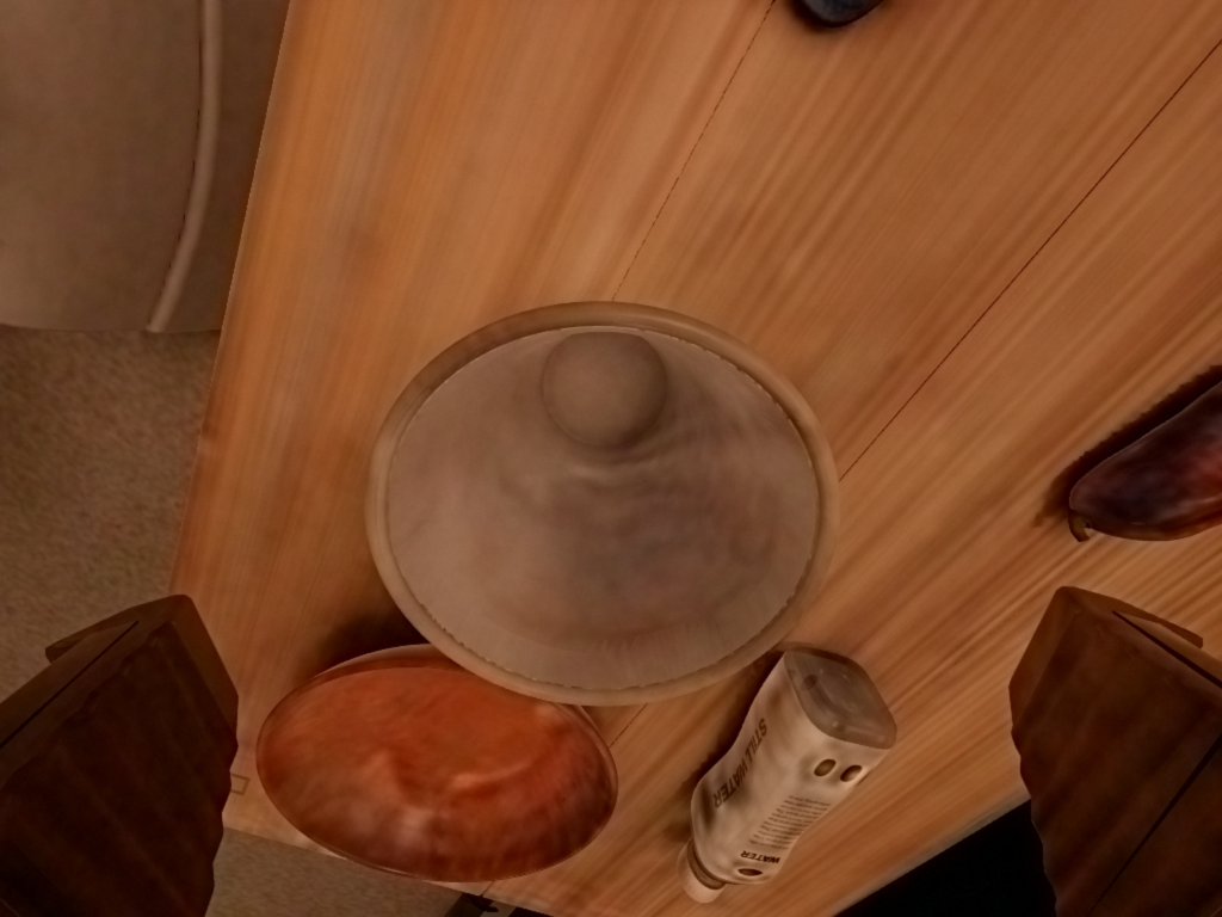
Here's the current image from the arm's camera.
range to the white printed water bottle ... 0.278 m
more remote of the dark vegetable and the orange bowl ... The orange bowl
the whitish cup camera range ... 0.197 m
